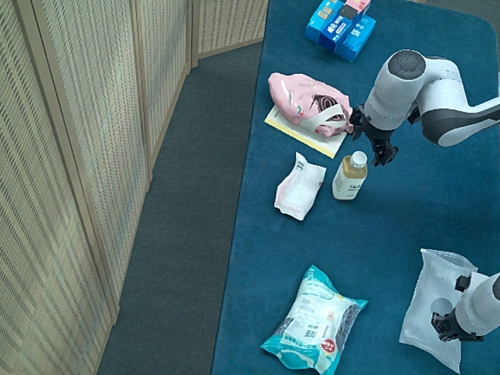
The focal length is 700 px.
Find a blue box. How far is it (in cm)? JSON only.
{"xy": [346, 50], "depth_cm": 195.9}
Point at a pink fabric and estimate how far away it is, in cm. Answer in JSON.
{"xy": [312, 109], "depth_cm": 177.8}
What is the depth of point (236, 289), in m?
1.616
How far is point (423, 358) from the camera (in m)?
1.638
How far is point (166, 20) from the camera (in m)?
2.071
